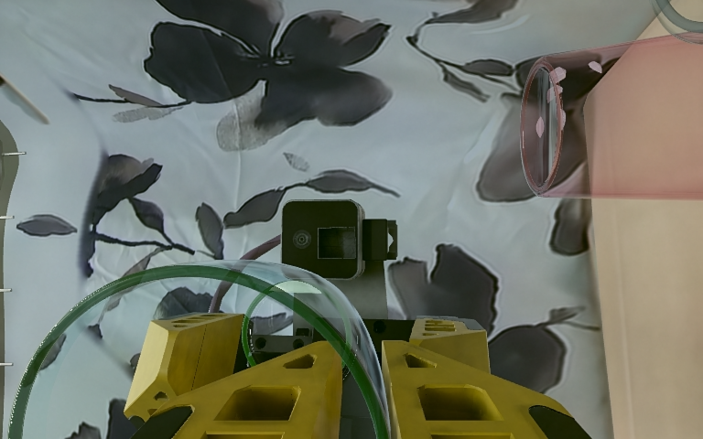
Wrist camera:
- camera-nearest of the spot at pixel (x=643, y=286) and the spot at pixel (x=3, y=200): the spot at pixel (x=643, y=286)
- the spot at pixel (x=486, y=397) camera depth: 0.067 meters
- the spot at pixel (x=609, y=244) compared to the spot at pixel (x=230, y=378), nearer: the spot at pixel (x=230, y=378)
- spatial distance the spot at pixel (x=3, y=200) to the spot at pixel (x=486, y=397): 1.882 meters
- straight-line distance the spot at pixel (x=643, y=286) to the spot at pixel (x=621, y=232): 0.059 meters
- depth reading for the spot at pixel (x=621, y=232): 0.414 meters
